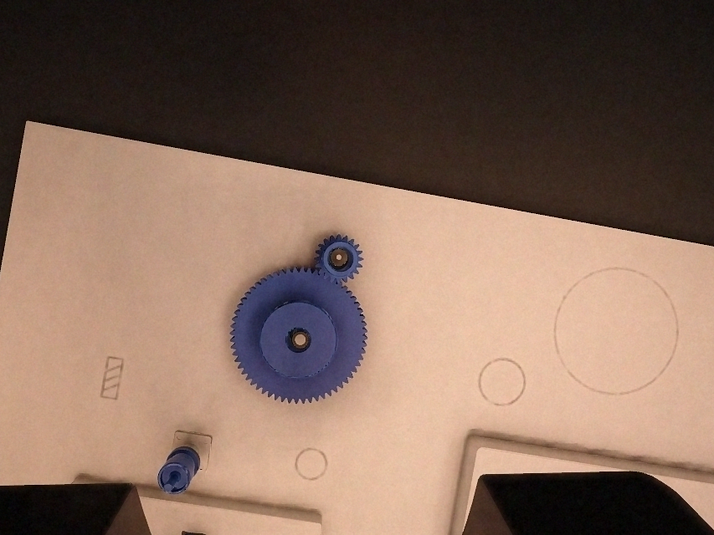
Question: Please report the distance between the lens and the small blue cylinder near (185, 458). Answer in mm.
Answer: About 184 mm.

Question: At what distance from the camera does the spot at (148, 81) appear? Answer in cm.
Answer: About 21 cm.

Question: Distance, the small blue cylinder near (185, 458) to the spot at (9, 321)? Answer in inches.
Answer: About 4 in.

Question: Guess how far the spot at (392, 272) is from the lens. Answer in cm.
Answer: About 21 cm.

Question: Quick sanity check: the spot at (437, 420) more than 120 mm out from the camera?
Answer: Yes.

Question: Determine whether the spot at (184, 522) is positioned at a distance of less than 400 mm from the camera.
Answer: Yes.

